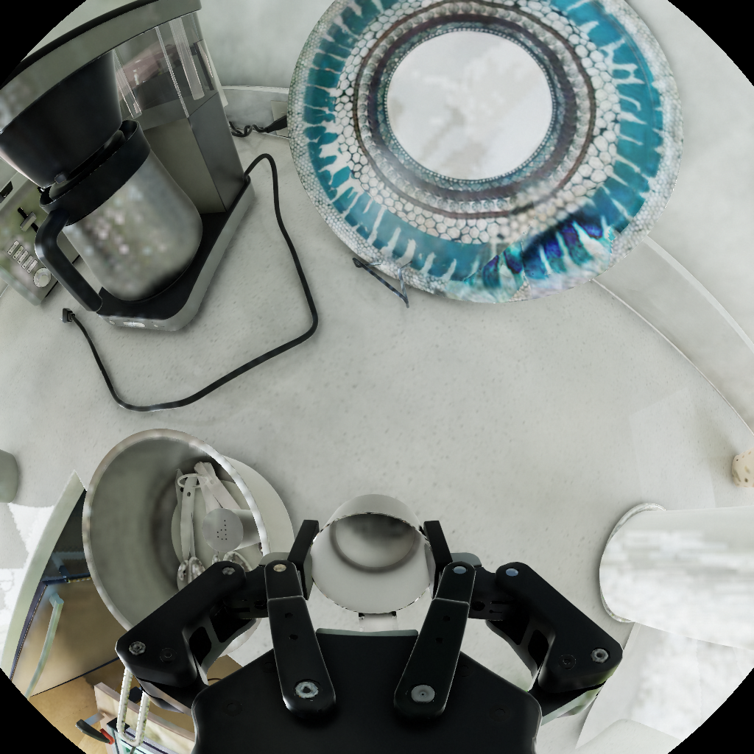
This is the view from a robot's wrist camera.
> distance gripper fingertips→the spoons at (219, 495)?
19.7 cm
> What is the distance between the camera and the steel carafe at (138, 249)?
25.8 cm
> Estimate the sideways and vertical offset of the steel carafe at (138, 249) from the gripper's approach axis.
Left by 24.4 cm, up by 20.0 cm
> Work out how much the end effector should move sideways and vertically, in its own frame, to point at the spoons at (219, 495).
Left by 14.8 cm, down by 4.5 cm
